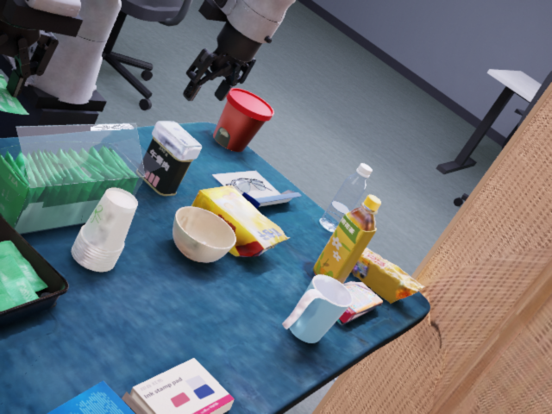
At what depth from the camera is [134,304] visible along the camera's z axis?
46.00 inches

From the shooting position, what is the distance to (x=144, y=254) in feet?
4.242

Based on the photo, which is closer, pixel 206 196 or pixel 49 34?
pixel 49 34

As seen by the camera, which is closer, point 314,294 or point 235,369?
point 235,369

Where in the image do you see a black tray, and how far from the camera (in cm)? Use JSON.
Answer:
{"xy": [16, 313], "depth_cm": 100.4}

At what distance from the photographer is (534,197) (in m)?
1.564

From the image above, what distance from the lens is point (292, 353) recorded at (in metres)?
1.266

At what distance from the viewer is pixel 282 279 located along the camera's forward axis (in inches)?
56.94

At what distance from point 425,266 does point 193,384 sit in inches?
36.83

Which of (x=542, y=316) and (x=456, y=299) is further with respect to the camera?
(x=456, y=299)

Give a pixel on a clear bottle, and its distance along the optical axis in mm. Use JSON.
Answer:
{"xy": [352, 191], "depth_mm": 1664}

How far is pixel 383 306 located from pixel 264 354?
0.404 metres

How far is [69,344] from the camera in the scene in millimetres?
1032

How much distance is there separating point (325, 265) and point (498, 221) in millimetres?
422

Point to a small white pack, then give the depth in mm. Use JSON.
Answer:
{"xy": [164, 134], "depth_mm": 1454}

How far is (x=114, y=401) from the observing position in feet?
3.011

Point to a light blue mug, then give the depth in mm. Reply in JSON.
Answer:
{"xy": [323, 291], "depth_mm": 1331}

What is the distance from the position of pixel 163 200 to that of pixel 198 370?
1.536ft

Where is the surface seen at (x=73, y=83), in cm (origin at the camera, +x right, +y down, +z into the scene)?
(-41.5, -25.4, 155.5)

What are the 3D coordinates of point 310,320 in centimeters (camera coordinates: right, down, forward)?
(5.8, 19.1, 128.0)

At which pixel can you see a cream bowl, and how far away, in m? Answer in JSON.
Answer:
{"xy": [200, 235], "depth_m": 1.403}

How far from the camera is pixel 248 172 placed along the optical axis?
175.7cm
